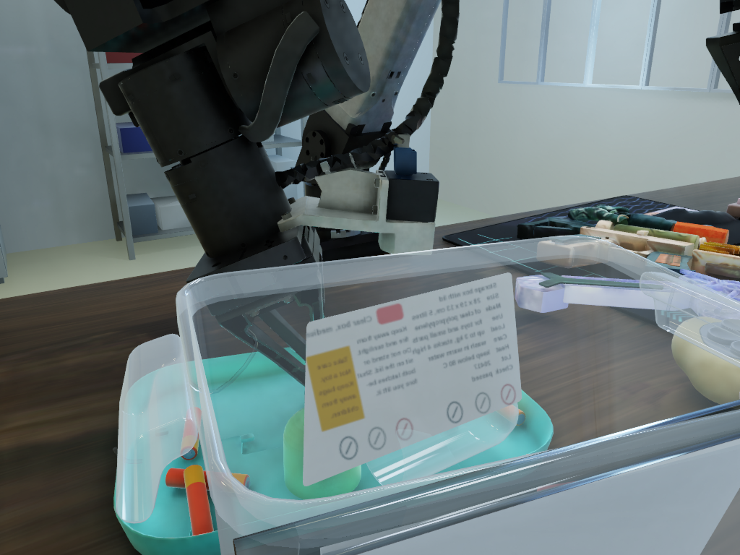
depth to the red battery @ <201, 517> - 28.1 centimetres
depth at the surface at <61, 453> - 35.5 centimetres
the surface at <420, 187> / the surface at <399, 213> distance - 1.9 centimetres
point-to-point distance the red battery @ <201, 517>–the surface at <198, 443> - 7.4 centimetres
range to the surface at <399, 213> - 34.3 centimetres
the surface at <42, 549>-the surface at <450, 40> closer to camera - the surface at <42, 549>
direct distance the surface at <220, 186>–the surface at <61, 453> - 19.0 centimetres
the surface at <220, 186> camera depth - 31.7 centimetres
